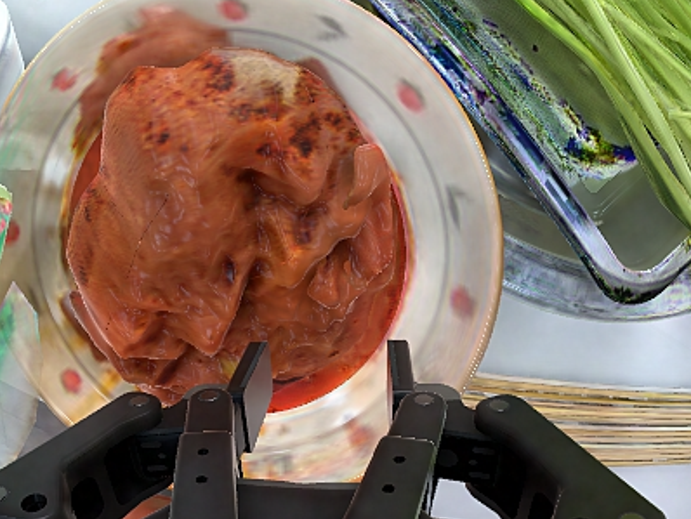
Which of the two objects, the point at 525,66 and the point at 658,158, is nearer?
the point at 658,158

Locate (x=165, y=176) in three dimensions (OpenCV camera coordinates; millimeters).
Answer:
(-62, -28, 155)

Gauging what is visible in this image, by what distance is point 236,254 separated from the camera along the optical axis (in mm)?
176

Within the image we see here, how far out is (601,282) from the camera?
0.631ft

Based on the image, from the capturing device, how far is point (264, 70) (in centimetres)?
16.9

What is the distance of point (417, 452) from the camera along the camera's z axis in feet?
0.294

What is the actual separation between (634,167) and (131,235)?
0.264 metres

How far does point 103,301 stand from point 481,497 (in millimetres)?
157

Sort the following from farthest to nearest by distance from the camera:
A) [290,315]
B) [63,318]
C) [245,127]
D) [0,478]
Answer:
1. [63,318]
2. [290,315]
3. [245,127]
4. [0,478]

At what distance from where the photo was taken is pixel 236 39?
177mm

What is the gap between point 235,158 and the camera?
0.166 m

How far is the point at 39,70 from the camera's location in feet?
0.532

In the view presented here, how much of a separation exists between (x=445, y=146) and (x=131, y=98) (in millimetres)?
122

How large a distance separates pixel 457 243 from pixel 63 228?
0.187 m

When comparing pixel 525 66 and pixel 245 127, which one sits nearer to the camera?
pixel 245 127

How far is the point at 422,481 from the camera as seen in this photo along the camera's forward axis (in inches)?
3.22

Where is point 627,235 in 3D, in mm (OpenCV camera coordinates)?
(149, -11, 222)
